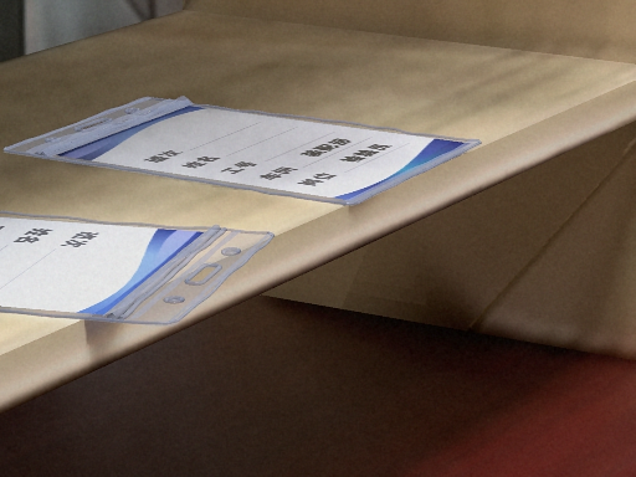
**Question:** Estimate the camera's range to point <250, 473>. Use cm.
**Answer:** Roughly 68.0cm.

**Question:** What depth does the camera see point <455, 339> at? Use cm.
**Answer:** Roughly 79.0cm.

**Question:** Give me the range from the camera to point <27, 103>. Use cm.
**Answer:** Roughly 69.9cm.

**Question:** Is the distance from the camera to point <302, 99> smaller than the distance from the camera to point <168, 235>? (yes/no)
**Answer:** No.

